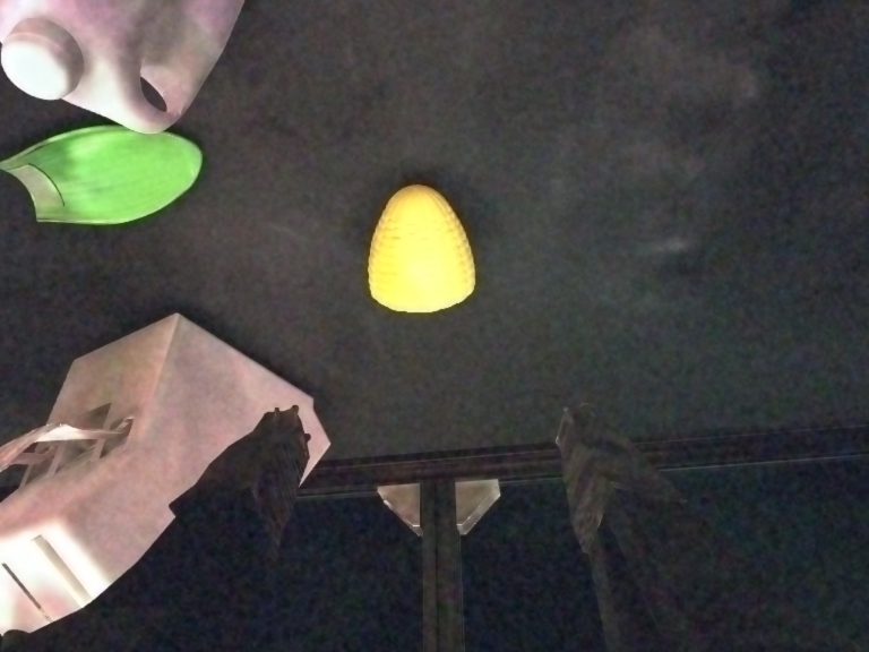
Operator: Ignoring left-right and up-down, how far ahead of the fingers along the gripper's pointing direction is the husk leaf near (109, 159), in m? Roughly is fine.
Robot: About 0.09m along the axis.
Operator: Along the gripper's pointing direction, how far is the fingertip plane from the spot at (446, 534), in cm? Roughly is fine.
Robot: 12cm forward.
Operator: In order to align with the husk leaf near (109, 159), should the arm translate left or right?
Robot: That's left.
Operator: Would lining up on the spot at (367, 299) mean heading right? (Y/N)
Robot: N
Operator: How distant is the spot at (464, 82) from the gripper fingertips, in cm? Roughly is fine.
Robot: Approximately 11cm.
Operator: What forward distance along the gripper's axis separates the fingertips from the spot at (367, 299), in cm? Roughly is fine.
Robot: About 12cm along the axis.
